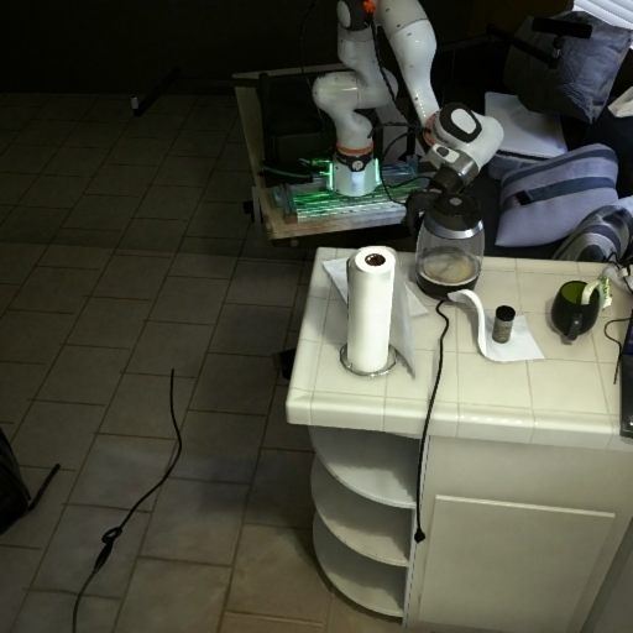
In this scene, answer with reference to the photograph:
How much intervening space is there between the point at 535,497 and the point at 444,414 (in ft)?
1.10

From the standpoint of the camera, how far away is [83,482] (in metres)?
2.60

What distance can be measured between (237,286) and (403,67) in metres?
1.63

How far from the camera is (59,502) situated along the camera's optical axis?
2539mm

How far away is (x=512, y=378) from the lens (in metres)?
1.64

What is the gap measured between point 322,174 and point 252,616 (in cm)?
143.9

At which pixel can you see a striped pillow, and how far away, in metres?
(589,177), 2.714 metres

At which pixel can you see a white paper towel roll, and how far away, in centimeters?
(381, 322), 157.4 centimeters

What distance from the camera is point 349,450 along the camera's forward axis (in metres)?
1.90

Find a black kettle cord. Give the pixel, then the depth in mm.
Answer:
(418,538), 1681 mm

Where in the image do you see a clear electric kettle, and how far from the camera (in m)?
[440, 267], 1.761 m

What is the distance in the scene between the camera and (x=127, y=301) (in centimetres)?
331.1

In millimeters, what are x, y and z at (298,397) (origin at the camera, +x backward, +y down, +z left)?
(-1612, 172, 38)

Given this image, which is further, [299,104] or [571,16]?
[571,16]

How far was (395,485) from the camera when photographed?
5.981 ft

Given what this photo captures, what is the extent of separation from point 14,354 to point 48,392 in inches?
11.49

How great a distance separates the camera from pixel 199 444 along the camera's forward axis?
2.71m

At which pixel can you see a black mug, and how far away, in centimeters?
(569, 310), 167.1 centimeters

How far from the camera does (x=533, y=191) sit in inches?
109.64

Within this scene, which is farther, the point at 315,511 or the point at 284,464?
the point at 284,464

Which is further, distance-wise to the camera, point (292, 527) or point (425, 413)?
point (292, 527)

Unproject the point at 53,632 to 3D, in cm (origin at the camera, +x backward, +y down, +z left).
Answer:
(-220.5, 91.9, 76.5)
